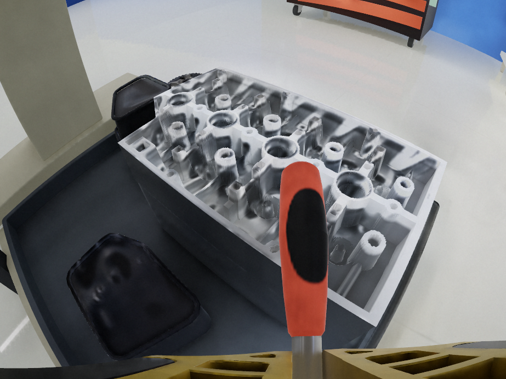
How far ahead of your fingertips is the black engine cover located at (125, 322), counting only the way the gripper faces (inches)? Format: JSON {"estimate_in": 7.9}
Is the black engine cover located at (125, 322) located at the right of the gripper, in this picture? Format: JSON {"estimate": false}
